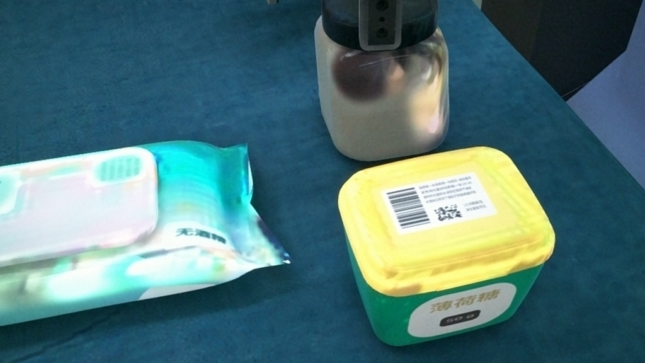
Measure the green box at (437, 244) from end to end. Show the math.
Physical span ≈ 9.0 cm
Opposite edges: (352, 265), (548, 219)
Span in pixels = √((548 - 352)² + (265 - 219)²) = 201 px
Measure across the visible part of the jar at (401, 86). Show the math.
Physical span ≈ 8.1 cm
Opposite edges: (318, 88), (448, 86)
Span in pixels = √((448 - 318)² + (88 - 86)²) = 130 px
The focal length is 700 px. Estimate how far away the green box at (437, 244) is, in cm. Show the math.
Distance = focal length · physical span / span in pixels = 700 · 9.0 / 201 = 31.3 cm
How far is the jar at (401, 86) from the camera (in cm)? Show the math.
Distance = focal length · physical span / span in pixels = 700 · 8.1 / 130 = 43.6 cm
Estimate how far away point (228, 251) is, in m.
0.357
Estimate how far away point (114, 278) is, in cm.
34.7
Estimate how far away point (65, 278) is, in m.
0.342
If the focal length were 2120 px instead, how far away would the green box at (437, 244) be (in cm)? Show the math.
Distance = focal length · physical span / span in pixels = 2120 · 9.0 / 201 = 94.9 cm
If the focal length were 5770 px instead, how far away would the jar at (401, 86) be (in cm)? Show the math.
Distance = focal length · physical span / span in pixels = 5770 · 8.1 / 130 = 359.5 cm
